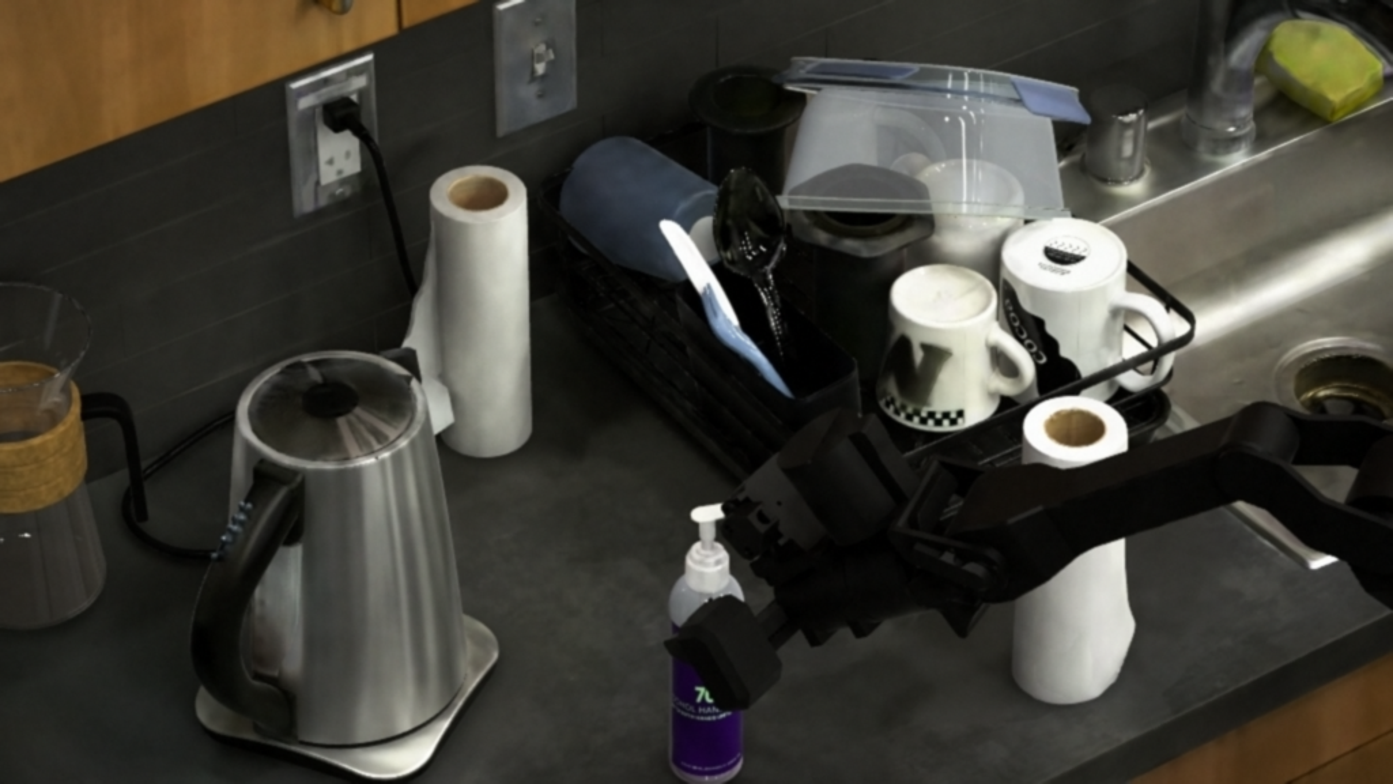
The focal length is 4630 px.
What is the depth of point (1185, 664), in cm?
305.6
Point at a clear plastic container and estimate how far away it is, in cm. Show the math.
Position in the image: (886, 138)
Edge pixels: (793, 148), (1056, 160)
Size in pixels = √((1056 − 793)² + (160 − 148)²) = 263 px
Physical size ≈ 18.4 cm
Distance = focal length × physical size ÷ size in pixels = 4630 × 18.4 ÷ 263 = 323.9 cm
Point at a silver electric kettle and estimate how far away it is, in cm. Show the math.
Position in the image: (302, 660)
Edge pixels: (289, 358), (341, 748)
Size in pixels = √((341 − 289)² + (748 − 358)²) = 393 px
Physical size ≈ 25.4 cm
Distance = focal length × physical size ÷ size in pixels = 4630 × 25.4 ÷ 393 = 299.2 cm
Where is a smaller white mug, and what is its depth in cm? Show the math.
Position in the image: (948, 389)
Edge pixels: (948, 431), (971, 269)
Size in pixels = √((971 − 948)² + (431 − 269)²) = 164 px
Physical size ≈ 11.2 cm
Distance = focal length × physical size ÷ size in pixels = 4630 × 11.2 ÷ 164 = 316.2 cm
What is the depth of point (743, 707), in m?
2.776
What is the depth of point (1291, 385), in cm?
351.0
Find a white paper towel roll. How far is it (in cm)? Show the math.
Position in the image: (475, 347)
Edge pixels: (411, 313), (529, 310)
Size in pixels = √((529 − 411)² + (313 − 310)²) = 118 px
Physical size ≈ 8.4 cm
Distance = focal length × physical size ÷ size in pixels = 4630 × 8.4 ÷ 118 = 329.6 cm
